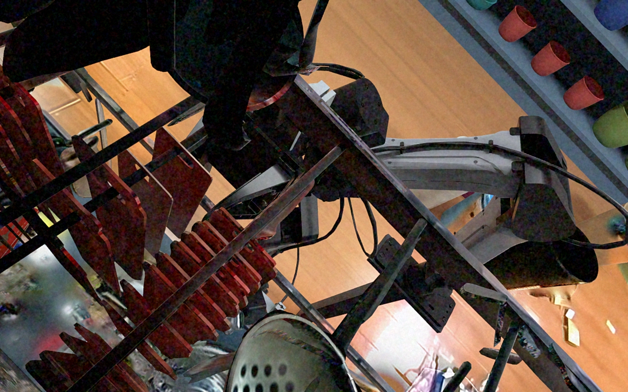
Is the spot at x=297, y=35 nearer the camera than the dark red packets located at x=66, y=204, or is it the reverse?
the spot at x=297, y=35
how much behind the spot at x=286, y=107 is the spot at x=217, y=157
approx. 0.129 m
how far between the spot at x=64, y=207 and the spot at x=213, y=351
approx. 0.839 m
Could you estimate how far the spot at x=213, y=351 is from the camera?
approx. 0.927 m
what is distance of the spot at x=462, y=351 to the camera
approx. 1.495 m
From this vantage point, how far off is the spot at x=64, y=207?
approx. 0.192 m
